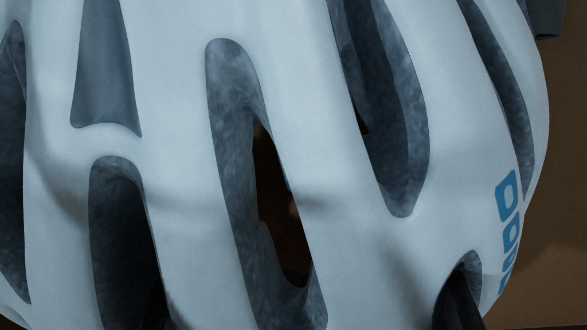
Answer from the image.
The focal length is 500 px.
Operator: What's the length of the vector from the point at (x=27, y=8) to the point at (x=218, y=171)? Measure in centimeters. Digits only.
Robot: 5.1
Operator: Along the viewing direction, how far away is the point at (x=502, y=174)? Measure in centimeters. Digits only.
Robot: 12.0
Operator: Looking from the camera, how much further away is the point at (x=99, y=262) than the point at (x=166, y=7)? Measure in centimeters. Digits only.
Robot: 2.9
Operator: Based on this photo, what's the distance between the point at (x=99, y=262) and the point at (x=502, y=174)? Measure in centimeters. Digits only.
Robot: 10.1
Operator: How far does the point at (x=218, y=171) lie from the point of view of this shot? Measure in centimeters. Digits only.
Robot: 10.4
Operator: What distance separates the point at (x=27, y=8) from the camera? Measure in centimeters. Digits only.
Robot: 10.1
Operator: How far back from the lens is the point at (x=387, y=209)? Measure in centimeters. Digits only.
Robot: 11.0
